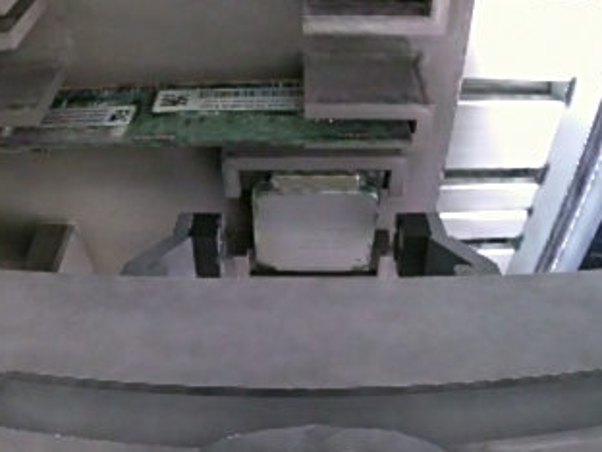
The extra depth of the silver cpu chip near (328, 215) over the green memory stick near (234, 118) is 35 mm.
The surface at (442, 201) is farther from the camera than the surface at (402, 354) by 99 mm.
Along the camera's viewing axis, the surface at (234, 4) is 151 mm out.
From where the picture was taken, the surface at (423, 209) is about 212 mm away.
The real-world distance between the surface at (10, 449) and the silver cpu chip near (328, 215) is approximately 125 mm.
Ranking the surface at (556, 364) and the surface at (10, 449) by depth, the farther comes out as the surface at (556, 364).
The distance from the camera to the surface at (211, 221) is 183 mm.
